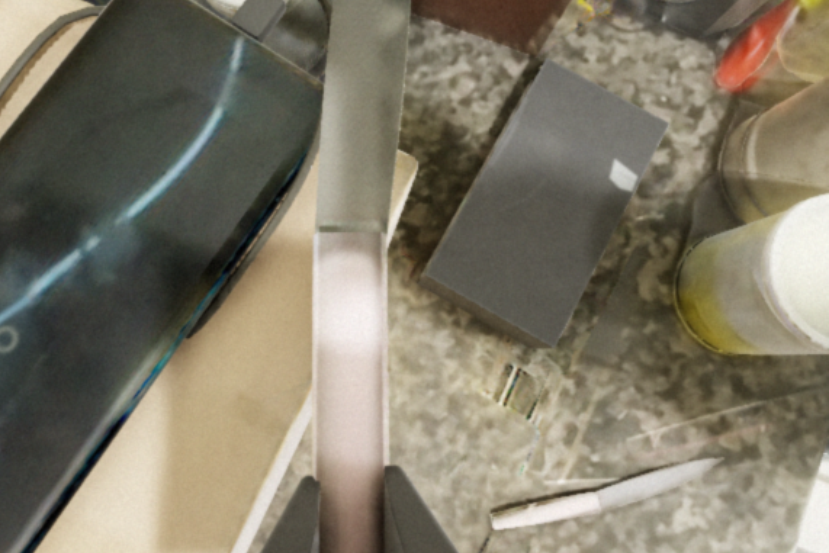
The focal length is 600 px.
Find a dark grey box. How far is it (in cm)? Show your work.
Pixel: (553, 237)
Endpoints: (482, 321), (606, 90)
Size in pixels = √((606 - 482)² + (321 - 90)²) = 262 px
Physical size ≈ 19.3 cm
Depth = focal length · physical size / size in pixels = 600 · 19.3 / 262 = 44.2 cm
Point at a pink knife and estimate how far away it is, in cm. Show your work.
Pixel: (357, 31)
Endpoints: (313, 252), (387, 254)
Size in pixels = √((387 - 313)² + (254 - 252)²) = 74 px
Physical size ≈ 1.4 cm
Depth = focal length · physical size / size in pixels = 600 · 1.4 / 74 = 11.4 cm
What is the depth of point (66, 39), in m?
0.171
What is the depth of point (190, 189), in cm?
15.6
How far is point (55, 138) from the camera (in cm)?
15.7
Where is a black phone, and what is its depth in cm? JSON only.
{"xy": [135, 201], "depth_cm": 15.5}
